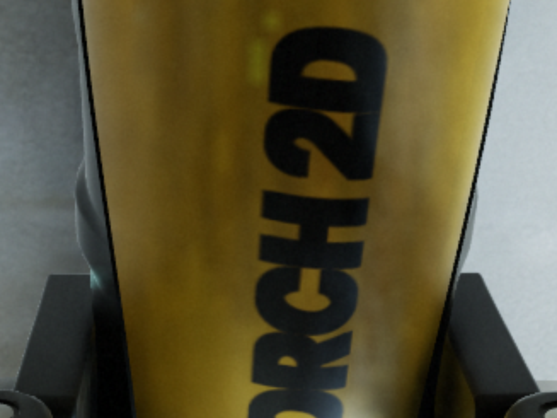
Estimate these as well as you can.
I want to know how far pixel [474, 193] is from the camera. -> about 15.1 cm
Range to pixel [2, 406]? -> about 13.4 cm
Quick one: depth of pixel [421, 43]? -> about 12.4 cm
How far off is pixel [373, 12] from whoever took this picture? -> about 11.9 cm
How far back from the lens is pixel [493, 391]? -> about 14.5 cm
